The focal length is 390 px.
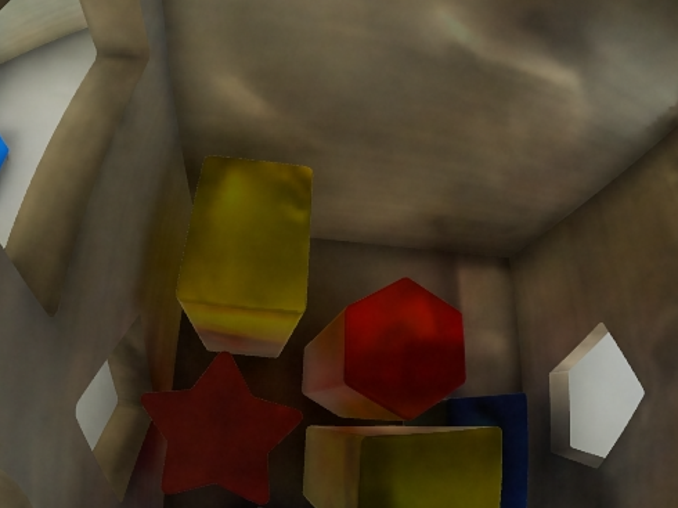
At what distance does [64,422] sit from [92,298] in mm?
16

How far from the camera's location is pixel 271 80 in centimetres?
6.7

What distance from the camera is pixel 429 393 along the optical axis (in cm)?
6.6

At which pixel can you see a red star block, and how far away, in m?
[205,445], 0.063 m

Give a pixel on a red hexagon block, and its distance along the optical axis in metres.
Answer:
[396, 349], 0.068 metres

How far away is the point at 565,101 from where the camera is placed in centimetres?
6.8

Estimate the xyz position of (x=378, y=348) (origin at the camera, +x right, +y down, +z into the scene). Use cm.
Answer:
(0.7, 1.7, 6.7)

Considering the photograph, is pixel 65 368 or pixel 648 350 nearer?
pixel 65 368

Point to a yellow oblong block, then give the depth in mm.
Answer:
[432, 497], 57 mm

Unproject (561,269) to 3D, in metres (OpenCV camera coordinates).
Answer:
(0.074, 0.006, 0.115)

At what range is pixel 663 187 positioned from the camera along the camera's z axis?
0.075 m

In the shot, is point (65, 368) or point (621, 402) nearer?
point (65, 368)

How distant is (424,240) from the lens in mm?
131

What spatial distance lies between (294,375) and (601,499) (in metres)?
0.100

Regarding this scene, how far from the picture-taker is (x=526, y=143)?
8.2cm

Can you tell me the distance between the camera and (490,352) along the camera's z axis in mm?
128

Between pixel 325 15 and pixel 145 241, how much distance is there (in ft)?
0.168

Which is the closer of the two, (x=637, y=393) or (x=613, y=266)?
(x=613, y=266)

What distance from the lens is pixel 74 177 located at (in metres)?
0.039

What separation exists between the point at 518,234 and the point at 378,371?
0.087 meters
